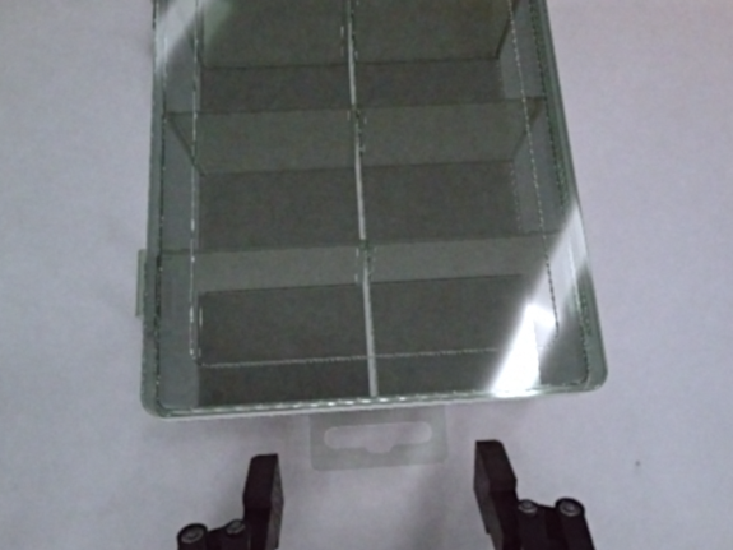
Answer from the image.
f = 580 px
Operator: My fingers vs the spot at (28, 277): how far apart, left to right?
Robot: My estimate is 13 cm left.
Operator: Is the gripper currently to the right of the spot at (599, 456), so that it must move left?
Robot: nope
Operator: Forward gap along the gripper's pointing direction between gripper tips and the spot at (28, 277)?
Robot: The spot at (28, 277): 8 cm.
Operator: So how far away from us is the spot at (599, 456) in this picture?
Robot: That's 21 cm.
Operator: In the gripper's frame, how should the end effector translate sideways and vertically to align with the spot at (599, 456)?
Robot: Move the gripper 8 cm right and 2 cm down.
